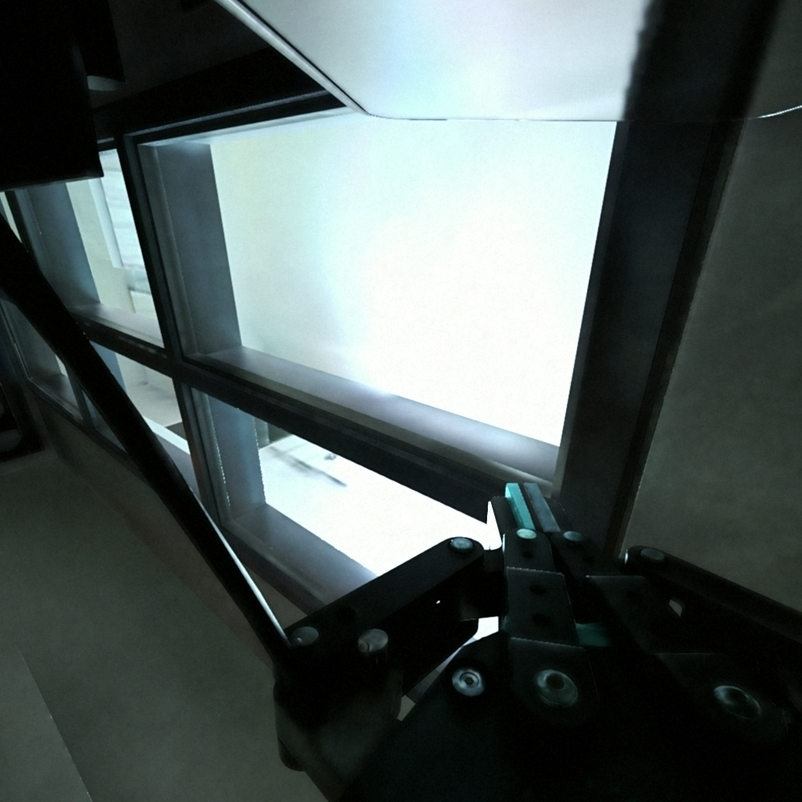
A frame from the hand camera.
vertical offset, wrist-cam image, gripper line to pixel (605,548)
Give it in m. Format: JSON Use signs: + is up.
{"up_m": -0.20}
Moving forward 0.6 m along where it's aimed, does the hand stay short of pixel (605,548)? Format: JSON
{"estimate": false}
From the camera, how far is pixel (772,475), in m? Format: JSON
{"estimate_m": 0.30}
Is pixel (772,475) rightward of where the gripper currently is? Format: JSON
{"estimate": true}
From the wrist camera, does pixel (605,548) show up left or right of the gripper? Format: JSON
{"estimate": "right"}
